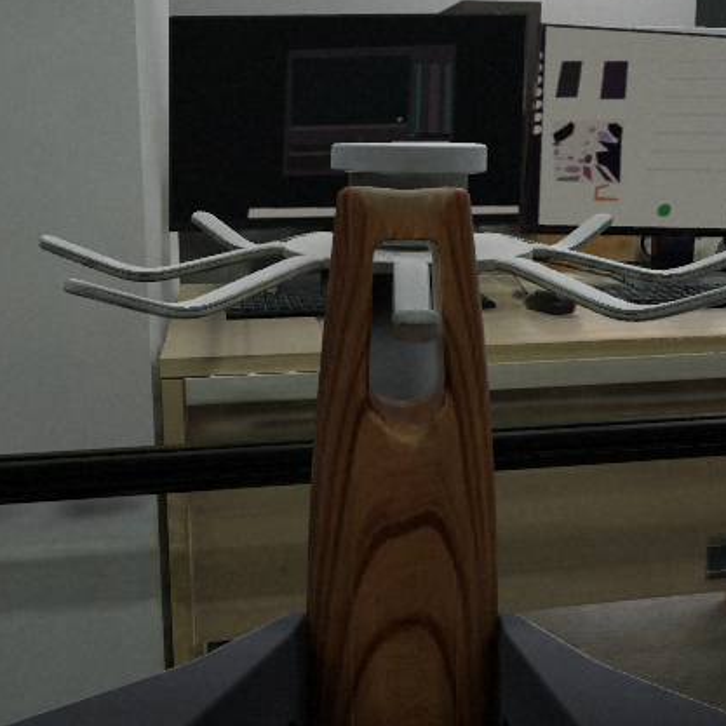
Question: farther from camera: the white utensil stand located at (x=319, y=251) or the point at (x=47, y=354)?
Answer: That's the point at (x=47, y=354).

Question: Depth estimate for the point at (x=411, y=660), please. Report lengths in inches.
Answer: Roughly 4.7in.

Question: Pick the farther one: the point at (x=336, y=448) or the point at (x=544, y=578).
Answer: The point at (x=544, y=578) is further.

